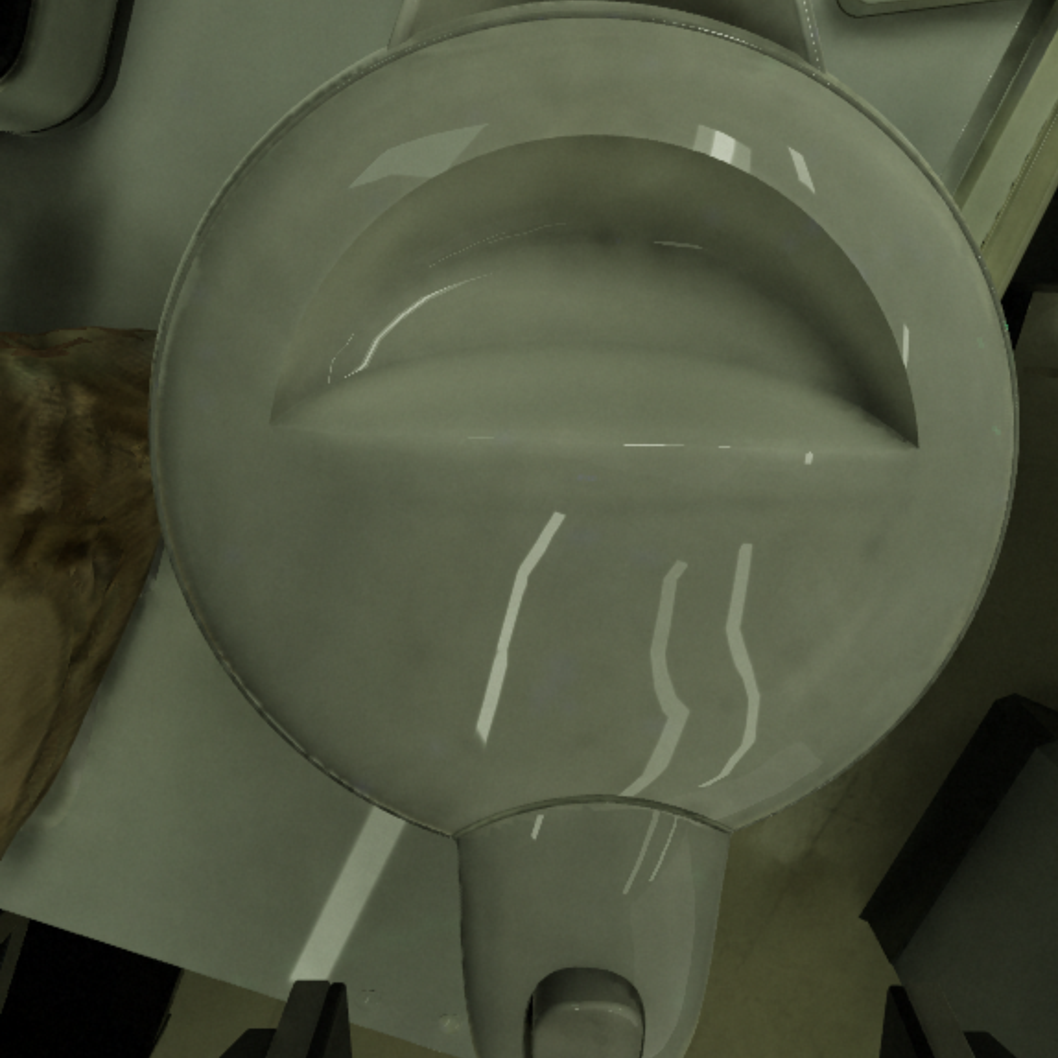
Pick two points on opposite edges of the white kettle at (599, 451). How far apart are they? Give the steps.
Real size ≈ 10.1 cm
Opposite edges: (350, 64), (818, 790)
Apparent size = √((818 - 350)² + (790 - 64)²) = 864 px
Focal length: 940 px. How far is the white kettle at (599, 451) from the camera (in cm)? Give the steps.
Distance = focal length × real size / apparent size = 940 × 10.1 / 864 = 11.0 cm
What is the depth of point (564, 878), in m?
0.121
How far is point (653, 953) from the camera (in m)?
0.129
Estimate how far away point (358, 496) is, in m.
0.100
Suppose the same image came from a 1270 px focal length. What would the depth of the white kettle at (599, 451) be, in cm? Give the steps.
Distance = focal length × real size / apparent size = 1270 × 10.1 / 864 = 14.8 cm
